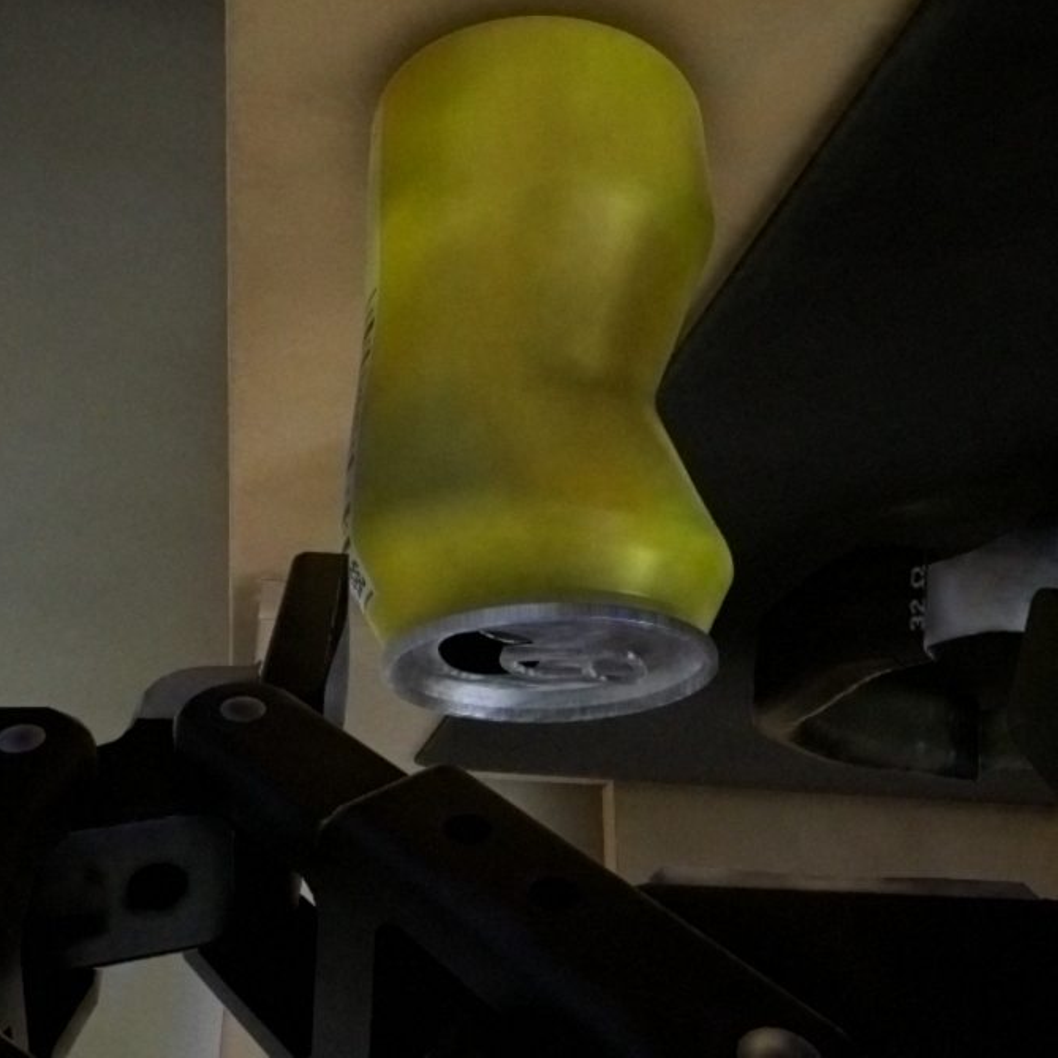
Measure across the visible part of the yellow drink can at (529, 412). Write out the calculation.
Actual span: about 12.7 cm
Endpoints: (508, 17), (546, 722)
Span in pixels = sqrt((546 - 508)^2 + (722 - 17)^2) = 706 px
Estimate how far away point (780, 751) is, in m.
0.642
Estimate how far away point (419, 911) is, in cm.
8.4
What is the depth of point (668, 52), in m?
0.243
